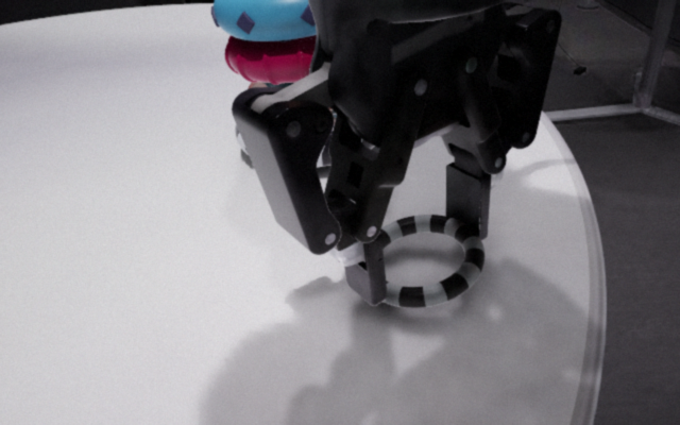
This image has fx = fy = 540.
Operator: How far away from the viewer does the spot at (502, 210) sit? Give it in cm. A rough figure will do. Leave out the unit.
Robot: 30
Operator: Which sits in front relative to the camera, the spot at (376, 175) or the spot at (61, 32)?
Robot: spot at (376, 175)
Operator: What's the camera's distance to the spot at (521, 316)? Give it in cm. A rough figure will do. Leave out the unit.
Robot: 24
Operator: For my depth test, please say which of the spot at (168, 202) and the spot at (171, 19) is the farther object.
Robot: spot at (171, 19)
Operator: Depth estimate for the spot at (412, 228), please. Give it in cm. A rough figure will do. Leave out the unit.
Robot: 27
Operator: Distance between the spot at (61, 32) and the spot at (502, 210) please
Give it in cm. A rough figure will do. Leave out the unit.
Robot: 64
